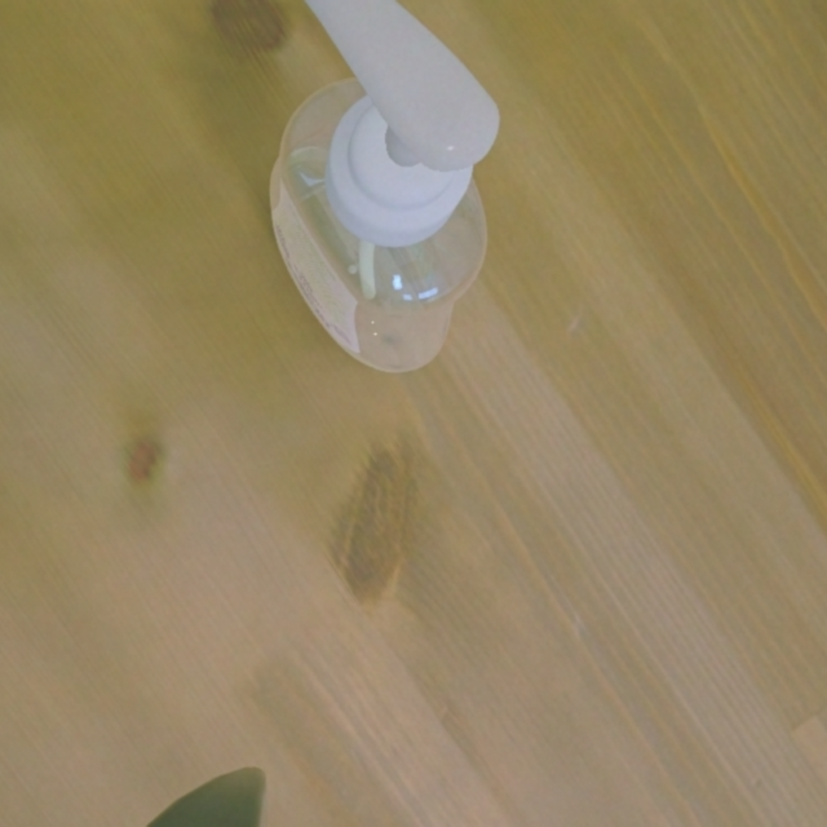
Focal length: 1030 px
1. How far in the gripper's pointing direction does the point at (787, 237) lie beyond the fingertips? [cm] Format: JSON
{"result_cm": 20.5}
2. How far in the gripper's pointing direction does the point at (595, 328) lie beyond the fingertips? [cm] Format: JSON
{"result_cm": 20.3}
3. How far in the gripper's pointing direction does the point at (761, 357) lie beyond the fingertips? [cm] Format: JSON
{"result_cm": 20.4}
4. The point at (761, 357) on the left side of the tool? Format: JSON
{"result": false}
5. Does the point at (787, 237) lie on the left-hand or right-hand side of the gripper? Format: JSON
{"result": "right"}
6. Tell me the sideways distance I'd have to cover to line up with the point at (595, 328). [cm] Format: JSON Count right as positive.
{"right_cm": 5.9}
